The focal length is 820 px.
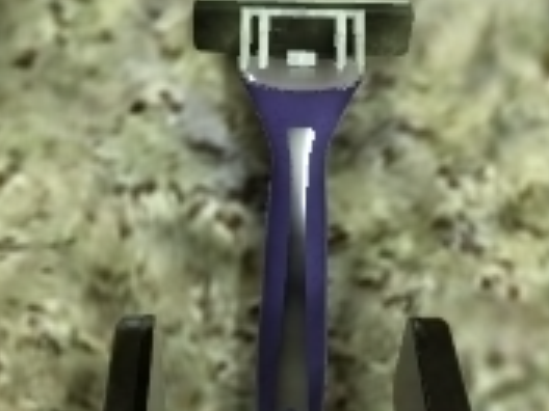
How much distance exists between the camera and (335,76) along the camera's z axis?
0.14 metres

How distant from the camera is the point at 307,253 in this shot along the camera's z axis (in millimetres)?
143

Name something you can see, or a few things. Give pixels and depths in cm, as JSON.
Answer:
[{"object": "purple bathroom utensil", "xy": [294, 312], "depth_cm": 14.6}]

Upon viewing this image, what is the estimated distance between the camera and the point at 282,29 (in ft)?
0.48

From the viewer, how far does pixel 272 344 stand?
14.9 centimetres

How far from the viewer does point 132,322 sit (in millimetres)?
129

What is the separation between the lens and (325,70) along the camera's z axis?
0.469ft

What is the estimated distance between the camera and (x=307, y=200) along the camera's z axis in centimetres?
14.2

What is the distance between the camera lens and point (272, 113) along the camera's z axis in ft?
0.47
